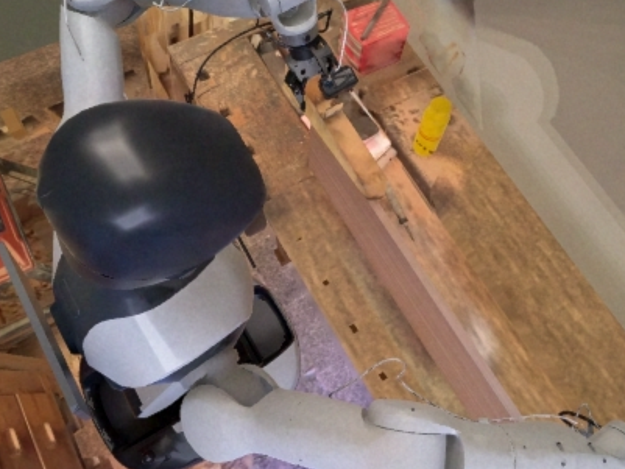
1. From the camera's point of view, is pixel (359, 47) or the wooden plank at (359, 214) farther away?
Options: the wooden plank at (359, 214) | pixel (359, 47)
pixel (359, 47)
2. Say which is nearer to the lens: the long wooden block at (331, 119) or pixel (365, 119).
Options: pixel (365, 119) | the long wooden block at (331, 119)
the long wooden block at (331, 119)
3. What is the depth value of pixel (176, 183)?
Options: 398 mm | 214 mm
398 mm
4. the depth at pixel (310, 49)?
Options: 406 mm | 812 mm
812 mm
